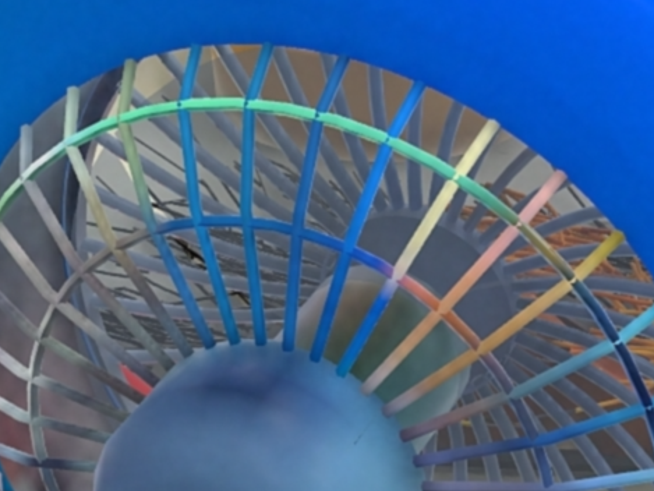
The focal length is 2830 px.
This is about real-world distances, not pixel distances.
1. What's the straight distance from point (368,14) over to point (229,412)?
Roughly 86 mm.
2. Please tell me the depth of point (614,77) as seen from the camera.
Roughly 562 mm.
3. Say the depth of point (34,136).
Roughly 651 mm.
